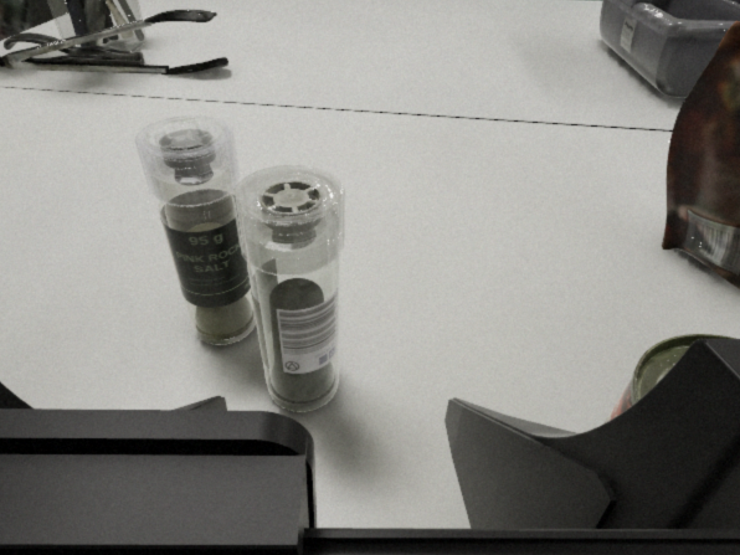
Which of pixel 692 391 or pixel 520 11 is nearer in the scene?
pixel 692 391

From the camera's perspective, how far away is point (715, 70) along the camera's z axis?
30.1 cm

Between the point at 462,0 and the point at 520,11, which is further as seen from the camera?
the point at 462,0

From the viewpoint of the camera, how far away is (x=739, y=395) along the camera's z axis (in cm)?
5.1

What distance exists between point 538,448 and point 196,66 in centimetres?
74.8

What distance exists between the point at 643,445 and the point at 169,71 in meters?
0.772

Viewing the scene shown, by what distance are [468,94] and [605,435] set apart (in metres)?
0.651

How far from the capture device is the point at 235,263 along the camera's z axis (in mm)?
273

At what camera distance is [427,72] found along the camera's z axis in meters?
0.723

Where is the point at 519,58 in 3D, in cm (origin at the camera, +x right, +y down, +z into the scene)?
(24.0, -35.3, 78.7)

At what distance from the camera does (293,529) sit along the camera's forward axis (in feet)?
0.118

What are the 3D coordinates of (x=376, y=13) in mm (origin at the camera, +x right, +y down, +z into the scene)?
(13, -548, 999)

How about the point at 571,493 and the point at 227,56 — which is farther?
the point at 227,56

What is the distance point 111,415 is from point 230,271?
0.239 metres

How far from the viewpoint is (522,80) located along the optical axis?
2.329ft

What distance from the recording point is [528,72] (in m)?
0.736

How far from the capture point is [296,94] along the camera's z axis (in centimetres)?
63.8
